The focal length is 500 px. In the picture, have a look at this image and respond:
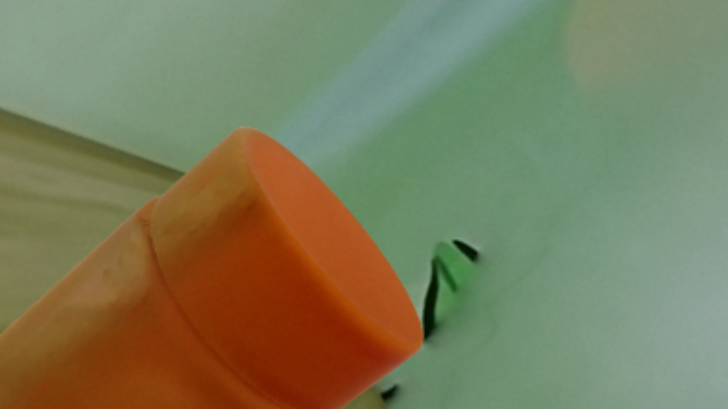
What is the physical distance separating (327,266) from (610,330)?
29.6 cm

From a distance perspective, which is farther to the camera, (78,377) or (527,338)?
(527,338)

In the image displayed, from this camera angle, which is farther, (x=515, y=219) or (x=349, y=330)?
(x=515, y=219)

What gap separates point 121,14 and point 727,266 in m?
0.346

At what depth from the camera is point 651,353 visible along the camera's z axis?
0.995 feet

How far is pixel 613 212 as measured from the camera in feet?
1.042

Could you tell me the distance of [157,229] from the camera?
0.077 m

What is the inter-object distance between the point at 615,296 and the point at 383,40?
22.8cm

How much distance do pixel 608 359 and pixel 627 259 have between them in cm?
6.3

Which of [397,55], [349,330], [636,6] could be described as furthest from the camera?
[397,55]

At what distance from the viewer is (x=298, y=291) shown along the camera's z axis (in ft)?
0.222

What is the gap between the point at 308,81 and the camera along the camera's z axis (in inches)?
13.50

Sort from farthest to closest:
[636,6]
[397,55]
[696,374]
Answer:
[397,55] > [636,6] > [696,374]

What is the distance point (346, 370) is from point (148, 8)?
21.1cm

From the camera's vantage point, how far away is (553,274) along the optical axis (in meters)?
0.326

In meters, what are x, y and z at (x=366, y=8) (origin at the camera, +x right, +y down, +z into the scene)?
(0.002, -0.121, 0.317)

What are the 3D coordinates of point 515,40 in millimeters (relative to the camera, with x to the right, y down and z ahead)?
(104, -112, 351)

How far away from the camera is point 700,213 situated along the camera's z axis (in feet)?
0.989

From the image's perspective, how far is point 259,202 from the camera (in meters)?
0.070

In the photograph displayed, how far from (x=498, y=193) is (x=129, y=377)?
0.302 meters

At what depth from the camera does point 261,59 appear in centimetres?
29.7

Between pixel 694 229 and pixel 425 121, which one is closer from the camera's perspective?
pixel 694 229

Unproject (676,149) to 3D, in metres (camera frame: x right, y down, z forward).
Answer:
(0.190, -0.033, 0.310)
